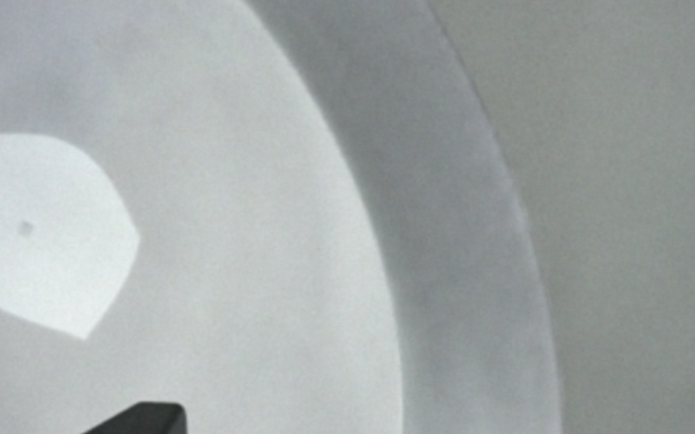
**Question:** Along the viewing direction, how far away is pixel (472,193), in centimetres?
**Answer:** 14.3 cm

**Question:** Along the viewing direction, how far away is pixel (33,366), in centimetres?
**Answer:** 28.8 cm

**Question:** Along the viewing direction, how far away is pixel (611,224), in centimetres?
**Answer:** 27.4 cm

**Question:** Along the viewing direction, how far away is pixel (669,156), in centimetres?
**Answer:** 26.9 cm

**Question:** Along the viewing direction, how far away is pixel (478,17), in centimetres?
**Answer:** 26.6 cm

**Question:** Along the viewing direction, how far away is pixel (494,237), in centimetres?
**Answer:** 14.4 cm

